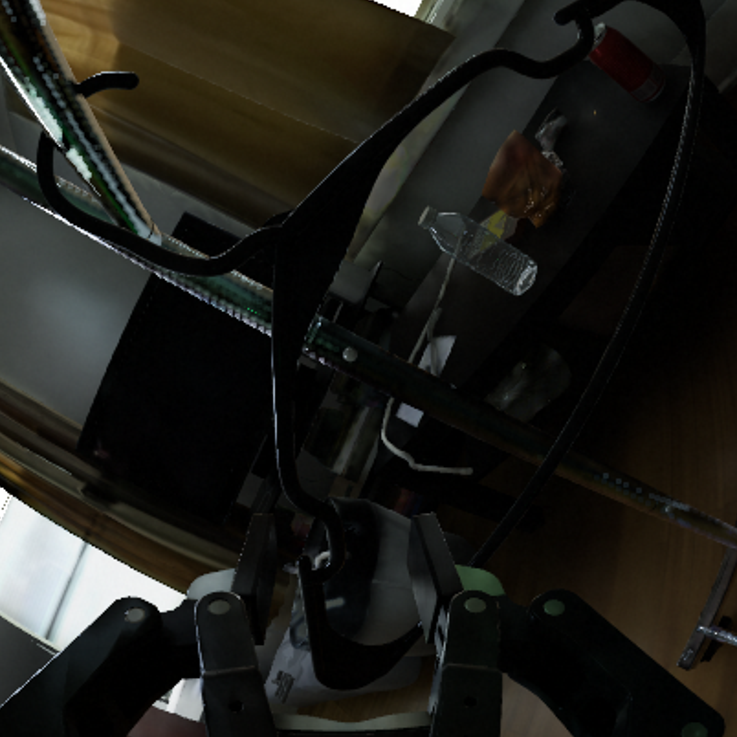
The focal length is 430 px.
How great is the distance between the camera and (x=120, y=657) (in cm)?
6.7

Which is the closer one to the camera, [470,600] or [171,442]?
[470,600]

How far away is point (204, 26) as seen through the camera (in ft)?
2.615

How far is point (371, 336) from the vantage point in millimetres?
1477

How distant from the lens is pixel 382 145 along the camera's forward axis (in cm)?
11.5

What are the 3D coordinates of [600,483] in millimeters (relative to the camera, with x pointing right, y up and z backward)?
(190, -98, -315)

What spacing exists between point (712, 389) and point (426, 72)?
976 mm

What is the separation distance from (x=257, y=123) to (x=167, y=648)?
1.315 meters

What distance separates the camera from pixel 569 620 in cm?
8.1

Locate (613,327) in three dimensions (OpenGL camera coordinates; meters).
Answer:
(0.449, 0.062, -0.706)

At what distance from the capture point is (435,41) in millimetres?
804

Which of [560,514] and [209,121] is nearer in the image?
[560,514]

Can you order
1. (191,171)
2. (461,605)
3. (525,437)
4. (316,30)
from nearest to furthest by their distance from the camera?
1. (461,605)
2. (525,437)
3. (316,30)
4. (191,171)

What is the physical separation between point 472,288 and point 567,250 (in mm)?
291

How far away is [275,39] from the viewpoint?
0.838 metres

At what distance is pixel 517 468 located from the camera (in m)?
1.147

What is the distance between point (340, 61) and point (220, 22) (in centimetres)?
33.7
